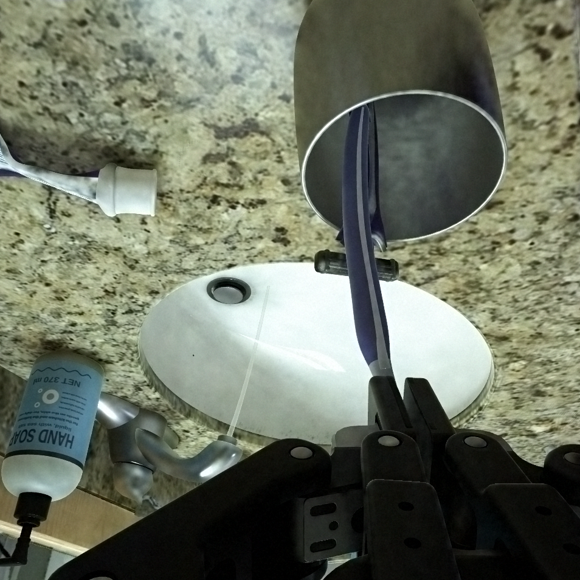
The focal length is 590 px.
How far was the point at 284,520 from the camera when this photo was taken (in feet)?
0.385

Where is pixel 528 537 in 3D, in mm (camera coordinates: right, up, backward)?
(35, -37, -87)

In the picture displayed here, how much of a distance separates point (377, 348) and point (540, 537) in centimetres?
9.5

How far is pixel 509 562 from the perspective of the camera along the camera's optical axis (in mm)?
92

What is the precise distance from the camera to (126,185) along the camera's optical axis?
355 millimetres

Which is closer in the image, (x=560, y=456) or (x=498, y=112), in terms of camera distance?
(x=560, y=456)

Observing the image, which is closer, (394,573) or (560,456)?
(394,573)

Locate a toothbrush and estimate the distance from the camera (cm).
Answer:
(365,281), 19.1 cm

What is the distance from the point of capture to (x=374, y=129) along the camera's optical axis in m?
0.256

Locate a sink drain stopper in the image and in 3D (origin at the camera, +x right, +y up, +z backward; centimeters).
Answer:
(227, 290), at (-7.8, 0.0, -73.5)

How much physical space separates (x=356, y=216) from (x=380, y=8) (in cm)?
8.3

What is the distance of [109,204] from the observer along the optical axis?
0.355 metres

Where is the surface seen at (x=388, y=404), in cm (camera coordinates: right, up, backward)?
(2.5, -2.8, -14.7)

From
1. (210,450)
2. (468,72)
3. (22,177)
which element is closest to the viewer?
(468,72)

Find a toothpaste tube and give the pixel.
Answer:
[84,182]

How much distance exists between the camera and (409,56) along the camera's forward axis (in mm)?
205

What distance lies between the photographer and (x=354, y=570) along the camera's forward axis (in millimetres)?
89

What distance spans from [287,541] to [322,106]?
0.499 feet

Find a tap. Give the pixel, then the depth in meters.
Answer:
(138, 427), 0.662 meters

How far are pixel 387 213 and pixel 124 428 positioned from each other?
0.491 meters

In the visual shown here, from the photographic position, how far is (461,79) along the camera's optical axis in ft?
0.668
